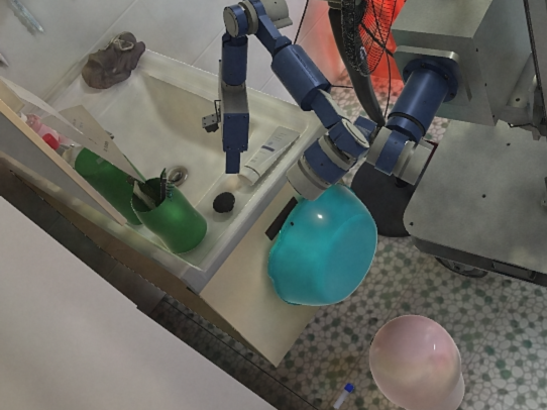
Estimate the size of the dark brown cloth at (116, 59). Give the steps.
Real size ≈ 19.3 cm
Edge pixels: (85, 82), (143, 41)
Size in the image = √((143 - 85)² + (82 - 41)²) = 71 px
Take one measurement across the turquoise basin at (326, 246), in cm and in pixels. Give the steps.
Real size ≈ 30.5 cm
Edge pixels: (297, 304), (353, 192)
Size in the image = √((353 - 297)² + (304 - 192)²) = 125 px
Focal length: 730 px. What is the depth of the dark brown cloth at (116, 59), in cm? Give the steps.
Distance = focal length × real size / size in the image = 730 × 19.3 / 71 = 198.4 cm
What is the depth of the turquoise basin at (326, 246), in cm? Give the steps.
Distance = focal length × real size / size in the image = 730 × 30.5 / 125 = 178.1 cm
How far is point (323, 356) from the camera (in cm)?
228.3
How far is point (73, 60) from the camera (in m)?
2.027
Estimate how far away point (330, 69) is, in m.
2.877
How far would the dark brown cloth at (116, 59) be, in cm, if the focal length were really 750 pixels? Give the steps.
Distance = focal length × real size / size in the image = 750 × 19.3 / 71 = 203.9 cm
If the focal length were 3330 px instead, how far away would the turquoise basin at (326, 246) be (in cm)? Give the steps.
Distance = focal length × real size / size in the image = 3330 × 30.5 / 125 = 812.5 cm
